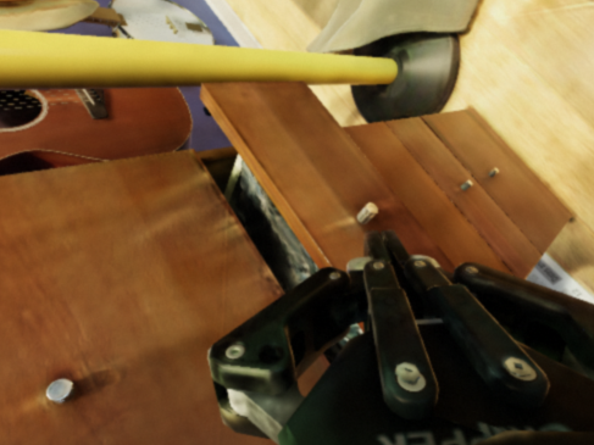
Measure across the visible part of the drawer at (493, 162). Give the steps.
True size ~ 34.7 cm
Opposite edges: (448, 112), (557, 235)
Size in the image = sqrt((557 - 448)**2 + (235 - 112)**2) = 164 px
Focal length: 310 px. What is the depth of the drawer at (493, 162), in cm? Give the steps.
Depth = focal length * true size / size in the image = 310 * 34.7 / 164 = 65.6 cm
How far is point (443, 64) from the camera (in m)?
0.795
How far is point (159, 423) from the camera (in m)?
0.205
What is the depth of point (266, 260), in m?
0.372
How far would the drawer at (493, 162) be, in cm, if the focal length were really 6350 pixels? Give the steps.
Depth = focal length * true size / size in the image = 6350 * 34.7 / 164 = 1343.6 cm
